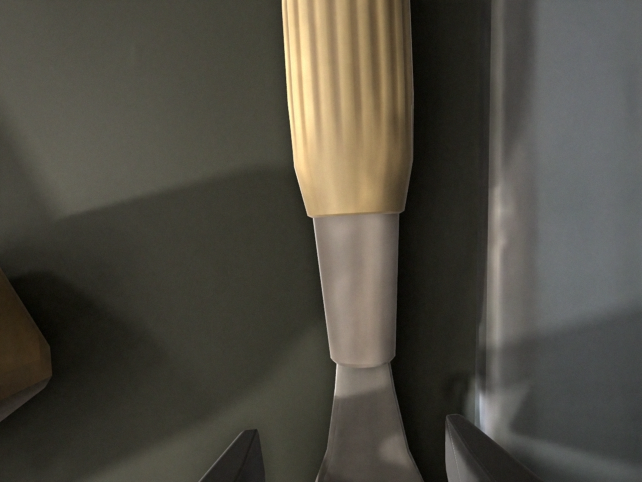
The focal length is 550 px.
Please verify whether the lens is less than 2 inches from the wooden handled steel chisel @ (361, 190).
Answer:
No.
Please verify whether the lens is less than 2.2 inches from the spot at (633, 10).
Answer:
No.
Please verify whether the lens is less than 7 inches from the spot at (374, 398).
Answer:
Yes.
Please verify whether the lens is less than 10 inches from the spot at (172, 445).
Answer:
Yes.
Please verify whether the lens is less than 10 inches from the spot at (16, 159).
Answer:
Yes.
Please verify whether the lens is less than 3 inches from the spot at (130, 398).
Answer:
No.
